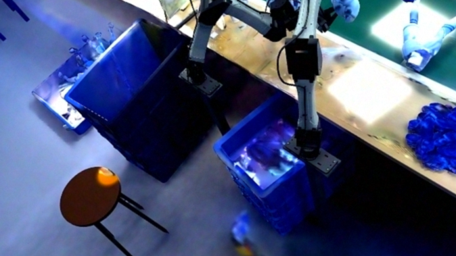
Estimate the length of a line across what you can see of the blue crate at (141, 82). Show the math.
True span ≈ 48.6 cm
Opposite edges: (104, 51), (176, 114)
Apparent span = √((176 − 104)² + (114 − 51)²) = 96 px
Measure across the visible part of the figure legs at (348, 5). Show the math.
True span ≈ 8.3 cm
Opposite edges: (334, 8), (359, 3)
Apparent span = √((359 − 334)² + (8 − 3)²) = 25 px
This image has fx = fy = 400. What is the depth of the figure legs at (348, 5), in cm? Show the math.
Depth = focal length × true span ÷ apparent span = 400 × 8.3 ÷ 25 = 132.8 cm
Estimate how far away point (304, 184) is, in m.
1.867
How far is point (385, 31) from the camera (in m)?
1.649
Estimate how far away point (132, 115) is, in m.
1.974
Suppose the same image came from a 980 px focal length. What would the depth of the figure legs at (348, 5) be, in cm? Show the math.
Depth = focal length × true span ÷ apparent span = 980 × 8.3 ÷ 25 = 325.4 cm
